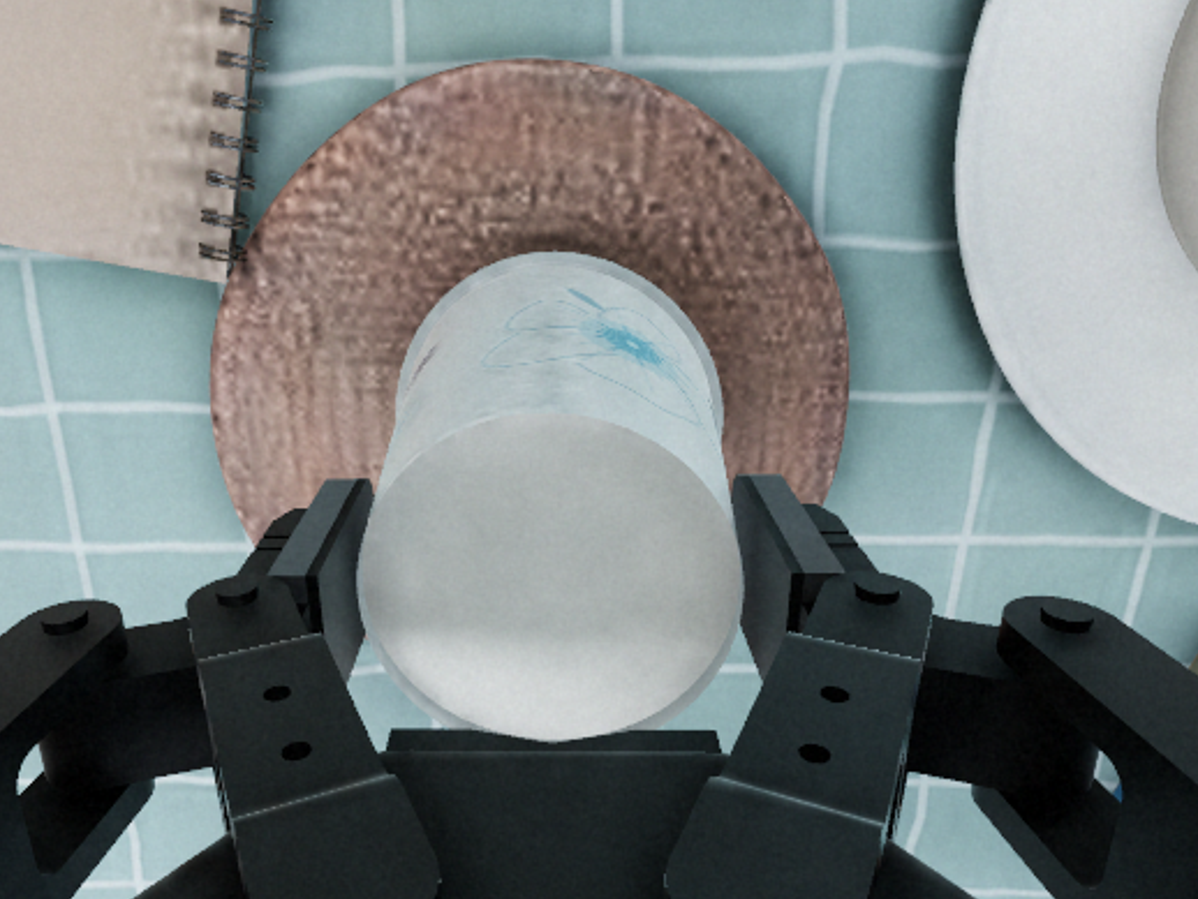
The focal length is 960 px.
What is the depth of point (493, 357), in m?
0.152
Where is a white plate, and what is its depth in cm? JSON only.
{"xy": [1060, 262], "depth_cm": 21.5}
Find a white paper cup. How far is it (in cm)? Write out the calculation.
Pixel: (556, 516)
Edges: (368, 518), (725, 475)
Size in the image = √((725 - 368)² + (518 - 475)²) = 360 px
Physical size ≈ 5.2 cm
Distance from the camera = focal length × physical size / size in the image = 960 × 5.2 / 360 = 13.9 cm
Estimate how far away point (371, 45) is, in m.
0.214
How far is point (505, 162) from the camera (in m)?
0.215
